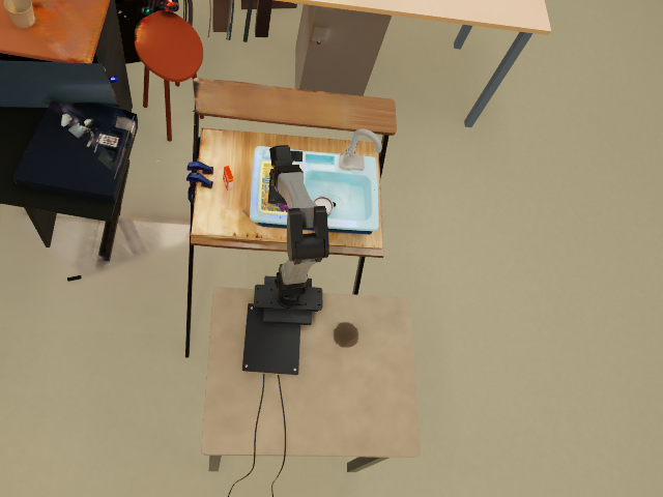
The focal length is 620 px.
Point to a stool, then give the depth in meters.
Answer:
(169,39), 2.509 meters

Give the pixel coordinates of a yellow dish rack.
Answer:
(266,169)

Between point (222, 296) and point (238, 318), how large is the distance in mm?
82

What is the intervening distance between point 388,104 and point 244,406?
1075 millimetres

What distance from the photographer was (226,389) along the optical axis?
1.703m

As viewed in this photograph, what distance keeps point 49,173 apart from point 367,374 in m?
1.139

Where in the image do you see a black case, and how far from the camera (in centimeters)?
[79, 105], 201.8 centimeters

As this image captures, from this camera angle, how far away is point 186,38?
252.7 centimetres

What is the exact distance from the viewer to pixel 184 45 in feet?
8.242

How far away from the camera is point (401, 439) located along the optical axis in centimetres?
173.4

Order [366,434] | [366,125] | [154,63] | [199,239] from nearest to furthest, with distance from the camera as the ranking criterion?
[366,434] < [199,239] < [366,125] < [154,63]

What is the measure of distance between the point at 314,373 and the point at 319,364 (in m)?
0.029

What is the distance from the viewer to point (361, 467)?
2.202m

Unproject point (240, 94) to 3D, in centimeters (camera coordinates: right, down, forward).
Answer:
(-28.8, -48.9, 197.5)

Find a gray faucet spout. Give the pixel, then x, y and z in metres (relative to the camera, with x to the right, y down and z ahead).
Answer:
[349,154], at (0.056, -0.288, 1.910)

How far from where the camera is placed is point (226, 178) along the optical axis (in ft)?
6.219

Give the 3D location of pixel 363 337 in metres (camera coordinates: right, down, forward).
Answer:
(0.094, 0.262, 1.840)

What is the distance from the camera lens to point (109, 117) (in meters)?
2.019

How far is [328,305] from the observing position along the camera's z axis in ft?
6.105

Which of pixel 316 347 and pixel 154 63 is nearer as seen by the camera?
pixel 316 347

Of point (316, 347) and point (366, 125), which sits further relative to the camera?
point (366, 125)
